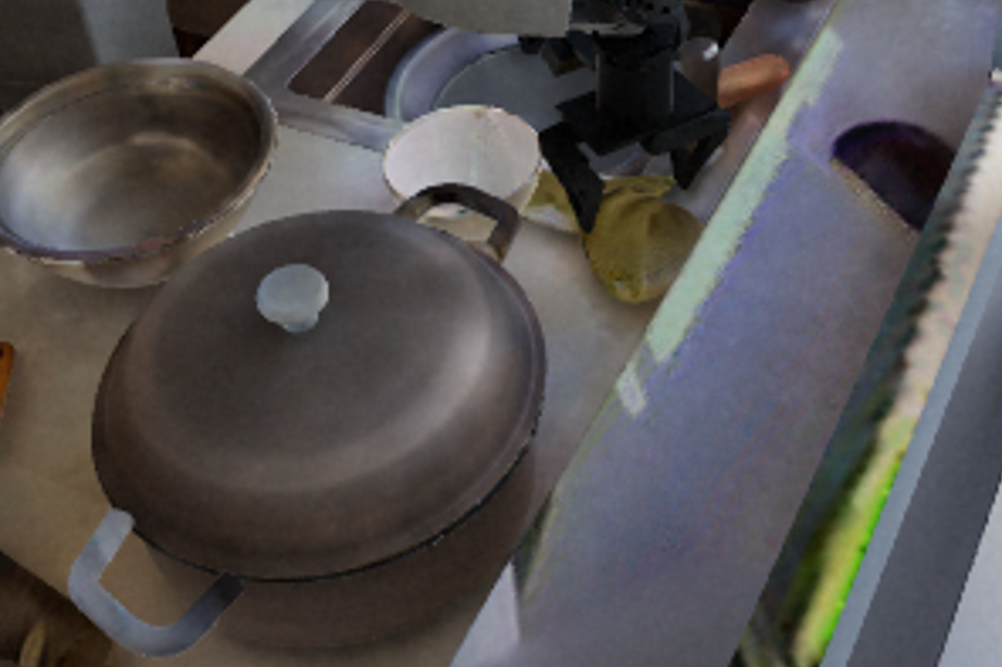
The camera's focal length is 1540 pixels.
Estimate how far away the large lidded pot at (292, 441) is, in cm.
102.8
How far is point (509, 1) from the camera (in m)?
1.045
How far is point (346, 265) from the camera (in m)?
1.041
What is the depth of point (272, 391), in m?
0.971
